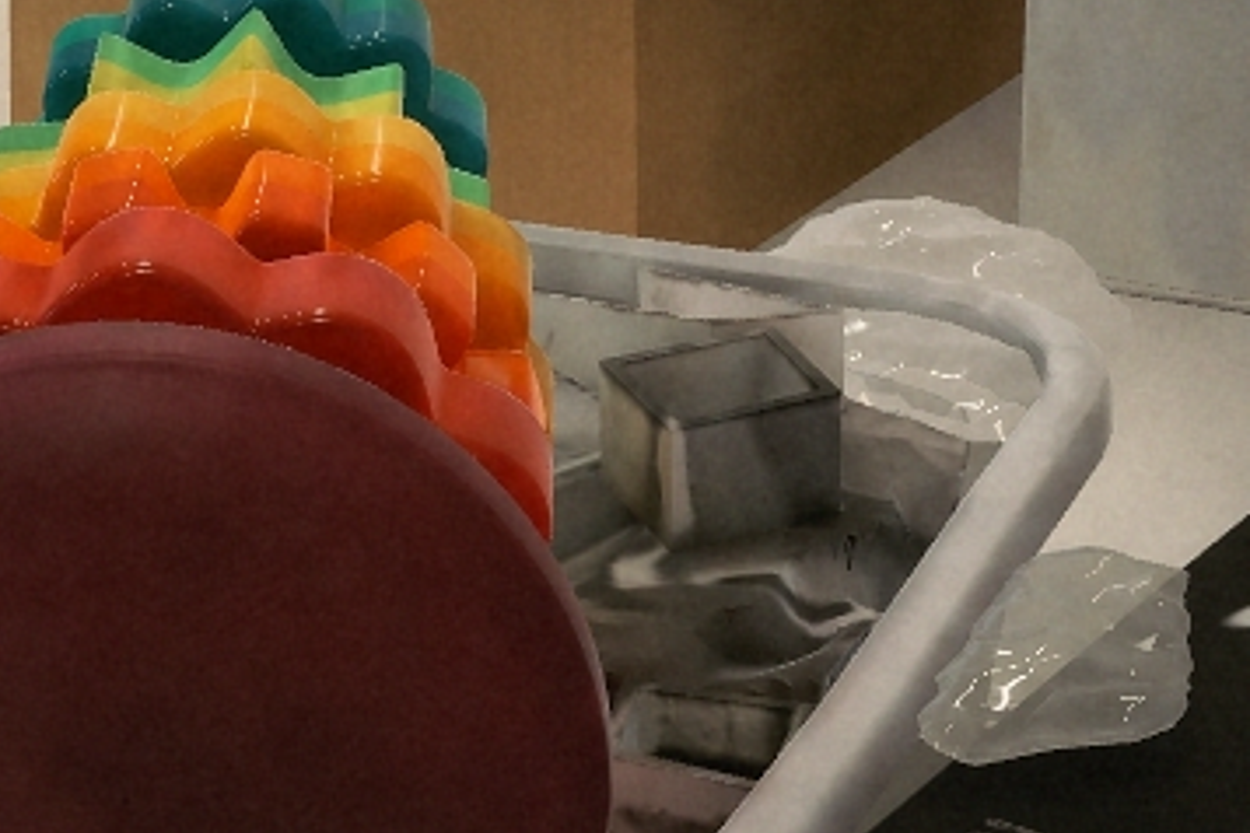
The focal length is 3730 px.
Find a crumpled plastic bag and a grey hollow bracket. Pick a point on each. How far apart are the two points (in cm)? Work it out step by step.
Crumpled plastic bag: pixel (1010, 694), depth ≈ 66.4 cm
Grey hollow bracket: pixel (709, 435), depth ≈ 76.3 cm
Gap in the image plane ≈ 6.6 cm
Depth gap = 76.3 − 66.4 = 9.9 cm
Distance = √(gap in the image plane² + depth gap²) = √(6.6² + 9.9²) = 11.9 cm
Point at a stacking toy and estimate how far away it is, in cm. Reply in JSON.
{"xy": [232, 582], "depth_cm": 57.6}
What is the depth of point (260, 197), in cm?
65.0
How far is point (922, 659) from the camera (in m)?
0.693
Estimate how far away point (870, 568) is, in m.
0.777
